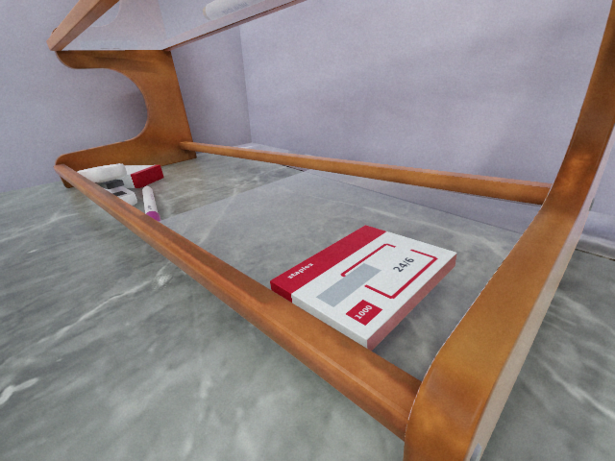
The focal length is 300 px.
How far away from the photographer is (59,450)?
0.307ft

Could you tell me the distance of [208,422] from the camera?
0.098 metres

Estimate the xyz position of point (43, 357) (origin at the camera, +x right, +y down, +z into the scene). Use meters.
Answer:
(-0.113, 0.054, 0.129)

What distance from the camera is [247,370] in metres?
0.114

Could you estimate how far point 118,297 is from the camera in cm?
16.4

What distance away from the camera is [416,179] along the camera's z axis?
212 millimetres

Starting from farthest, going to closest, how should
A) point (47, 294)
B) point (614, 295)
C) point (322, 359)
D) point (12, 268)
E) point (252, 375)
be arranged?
point (12, 268), point (47, 294), point (614, 295), point (252, 375), point (322, 359)

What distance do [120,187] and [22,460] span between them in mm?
282

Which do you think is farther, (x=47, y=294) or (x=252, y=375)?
(x=47, y=294)

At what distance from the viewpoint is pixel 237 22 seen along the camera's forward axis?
0.294 metres

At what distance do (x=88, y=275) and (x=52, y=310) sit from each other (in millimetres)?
33

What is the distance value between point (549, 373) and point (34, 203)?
47.0 cm

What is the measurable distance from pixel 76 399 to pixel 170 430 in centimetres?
4.2

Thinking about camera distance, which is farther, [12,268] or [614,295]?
[12,268]

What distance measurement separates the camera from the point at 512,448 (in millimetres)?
83

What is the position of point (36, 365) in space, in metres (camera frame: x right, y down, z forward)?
(-0.112, 0.056, 0.126)

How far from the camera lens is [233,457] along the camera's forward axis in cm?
8.7

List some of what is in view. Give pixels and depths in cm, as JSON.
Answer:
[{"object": "orange brown wooden shelf", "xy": [448, 342], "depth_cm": 6.5}]
